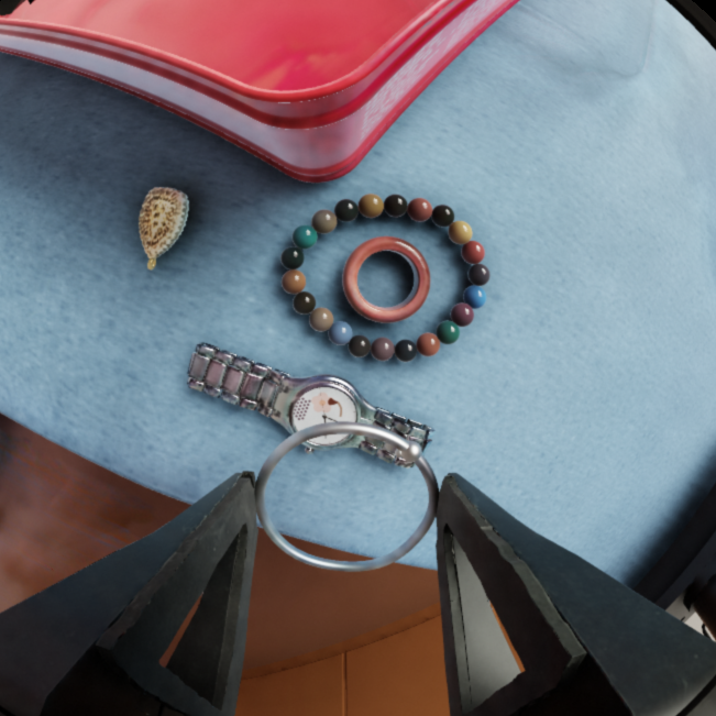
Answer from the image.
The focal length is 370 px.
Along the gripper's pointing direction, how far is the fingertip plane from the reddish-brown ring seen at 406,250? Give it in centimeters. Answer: 5.0
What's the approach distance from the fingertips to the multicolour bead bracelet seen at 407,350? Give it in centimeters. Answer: 4.4
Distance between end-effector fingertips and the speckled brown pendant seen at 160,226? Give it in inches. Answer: 4.2
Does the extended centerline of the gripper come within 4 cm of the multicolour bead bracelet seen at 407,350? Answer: Yes.
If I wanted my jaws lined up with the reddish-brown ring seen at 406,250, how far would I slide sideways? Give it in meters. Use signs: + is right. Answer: 0.018
